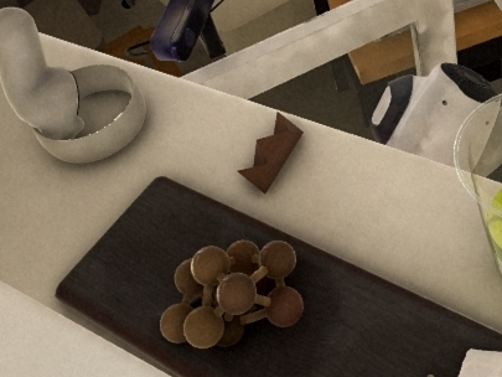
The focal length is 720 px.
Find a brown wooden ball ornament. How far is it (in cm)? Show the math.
Position in the image: (231, 315)
Edges: (221, 249), (235, 342)
Apparent size = √((235 − 221)² + (342 − 249)²) = 94 px
Physical size ≈ 6.0 cm
Distance = focal length × physical size ÷ apparent size = 720 × 6.0 ÷ 94 = 46.0 cm
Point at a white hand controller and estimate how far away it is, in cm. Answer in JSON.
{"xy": [21, 57], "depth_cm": 54.3}
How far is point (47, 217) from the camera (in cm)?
55.7
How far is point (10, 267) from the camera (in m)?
0.531
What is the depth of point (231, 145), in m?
0.578
